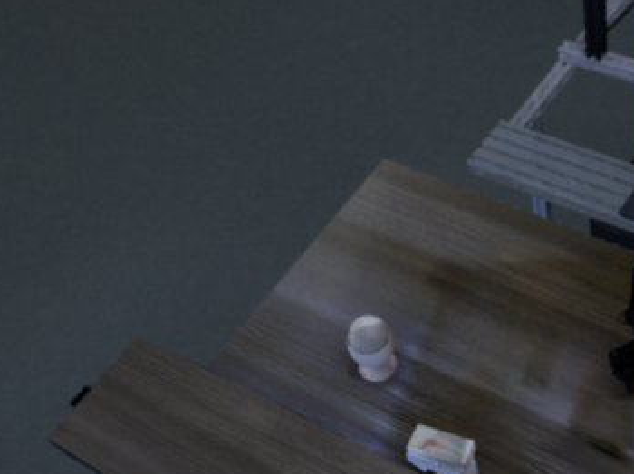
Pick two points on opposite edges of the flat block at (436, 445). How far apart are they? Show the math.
Actual span ≈ 6.1 cm
Edges: (411, 437), (470, 457)
Span in pixels = √((470 - 411)² + (457 - 437)²) = 62 px
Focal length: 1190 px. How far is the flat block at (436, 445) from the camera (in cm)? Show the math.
Distance from the camera = focal length × actual span / span in pixels = 1190 × 6.1 / 62 = 117.1 cm
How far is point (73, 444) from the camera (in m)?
1.153
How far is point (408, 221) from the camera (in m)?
1.406
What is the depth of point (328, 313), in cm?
134.8
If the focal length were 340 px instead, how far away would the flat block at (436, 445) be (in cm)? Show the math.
Distance from the camera = focal length × actual span / span in pixels = 340 × 6.1 / 62 = 33.5 cm
